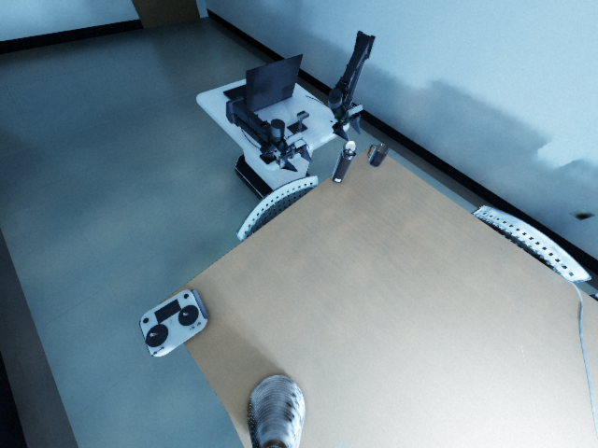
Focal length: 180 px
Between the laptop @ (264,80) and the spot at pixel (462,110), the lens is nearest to the laptop @ (264,80).
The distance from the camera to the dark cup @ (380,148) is 102.7 cm.
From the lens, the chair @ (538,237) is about 88.2 cm away.
